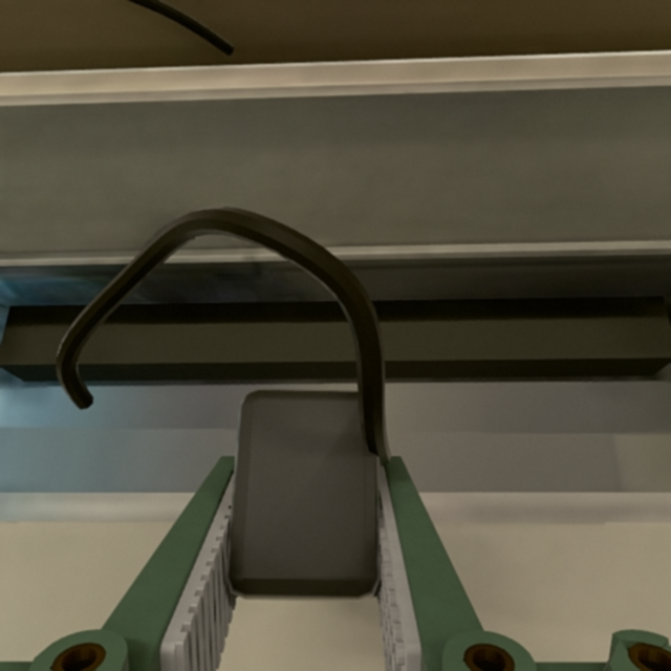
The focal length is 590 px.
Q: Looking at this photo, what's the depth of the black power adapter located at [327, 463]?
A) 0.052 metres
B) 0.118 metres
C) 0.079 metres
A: B
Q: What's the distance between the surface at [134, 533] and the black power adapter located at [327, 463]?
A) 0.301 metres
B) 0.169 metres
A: B
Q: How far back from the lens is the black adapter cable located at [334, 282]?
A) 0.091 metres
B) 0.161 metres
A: A
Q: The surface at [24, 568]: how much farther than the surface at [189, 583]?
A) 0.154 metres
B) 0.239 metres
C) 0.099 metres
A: A
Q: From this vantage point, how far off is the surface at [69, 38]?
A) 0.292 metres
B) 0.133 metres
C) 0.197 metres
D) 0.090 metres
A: A
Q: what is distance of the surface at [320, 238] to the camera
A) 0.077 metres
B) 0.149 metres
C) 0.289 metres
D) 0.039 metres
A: C
